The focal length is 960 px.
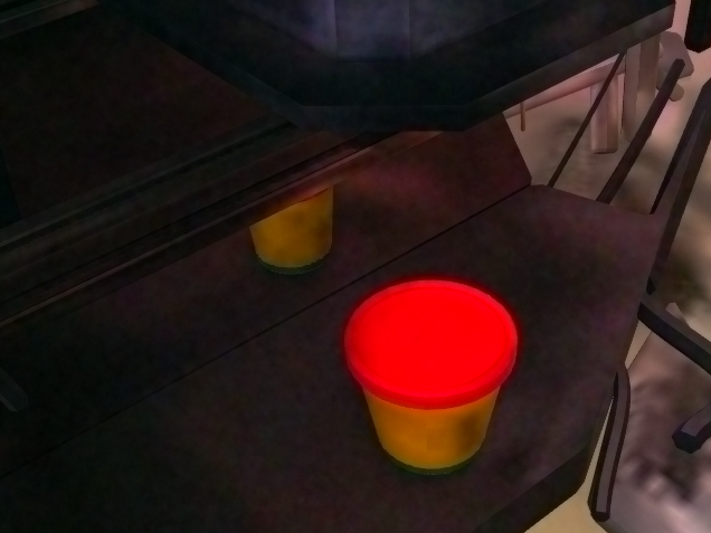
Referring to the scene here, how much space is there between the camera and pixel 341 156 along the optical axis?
28.8cm

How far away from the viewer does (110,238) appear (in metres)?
0.24

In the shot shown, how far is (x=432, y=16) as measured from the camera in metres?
0.28

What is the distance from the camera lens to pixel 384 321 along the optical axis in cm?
40.3

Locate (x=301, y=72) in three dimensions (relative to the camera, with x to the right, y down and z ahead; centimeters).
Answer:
(-1.6, -5.6, 28.3)

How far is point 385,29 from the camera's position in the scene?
278 mm

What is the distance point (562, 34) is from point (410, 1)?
5.0cm

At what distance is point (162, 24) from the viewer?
317 millimetres

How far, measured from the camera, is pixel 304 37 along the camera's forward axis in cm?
29.5

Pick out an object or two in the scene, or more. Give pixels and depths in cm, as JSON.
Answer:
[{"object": "dough tub", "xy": [441, 365], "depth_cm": 38.0}]

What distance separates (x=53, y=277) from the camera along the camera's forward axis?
239 mm

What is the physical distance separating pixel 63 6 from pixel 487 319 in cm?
21.5

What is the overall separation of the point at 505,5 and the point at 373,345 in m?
0.15

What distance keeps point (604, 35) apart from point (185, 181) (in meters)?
0.13

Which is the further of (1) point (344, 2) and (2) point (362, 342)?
(2) point (362, 342)

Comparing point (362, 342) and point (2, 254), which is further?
point (362, 342)

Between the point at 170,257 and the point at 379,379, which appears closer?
the point at 170,257

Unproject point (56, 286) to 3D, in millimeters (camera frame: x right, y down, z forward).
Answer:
(-77, 5, 246)
